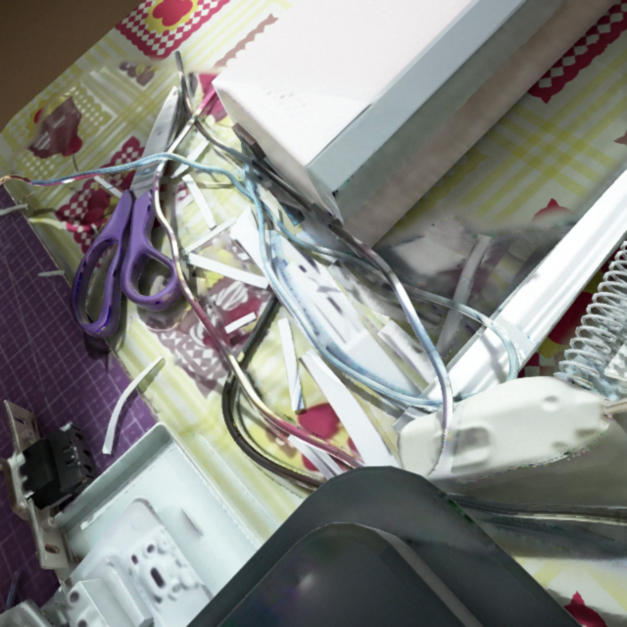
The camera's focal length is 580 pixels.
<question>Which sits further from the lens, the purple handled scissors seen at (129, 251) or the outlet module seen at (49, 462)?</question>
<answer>the purple handled scissors</answer>
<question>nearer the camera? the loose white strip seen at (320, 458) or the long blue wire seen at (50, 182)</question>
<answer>the loose white strip</answer>
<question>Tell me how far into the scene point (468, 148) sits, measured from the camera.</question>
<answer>12.4 in</answer>
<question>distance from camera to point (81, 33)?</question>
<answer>73.1 in</answer>
